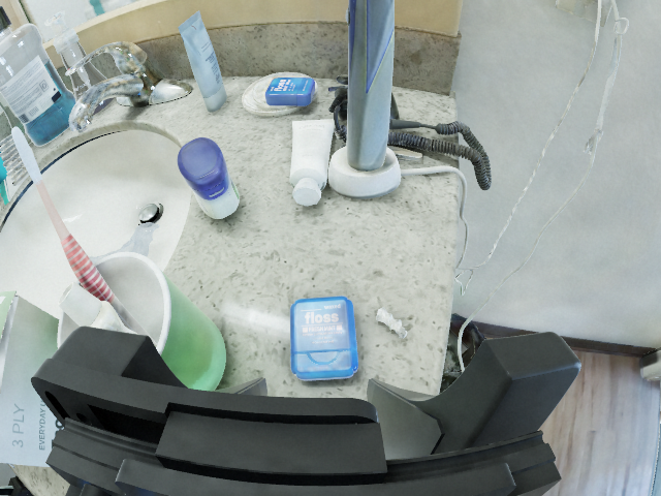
* **more distant: the crumpled scrap located at x=388, y=318 or the point at x=577, y=469:** point at x=577, y=469
* **true distance the electric toothbrush located at x=363, y=51 to the blue floss box located at x=326, y=345 (meters):** 0.175
* **which farther the pink toothbrush located at x=85, y=274 vs the electric toothbrush located at x=363, y=51:** electric toothbrush
* **farthest of the blue floss box located at x=326, y=345 and the light blue tube located at x=201, y=72:** light blue tube
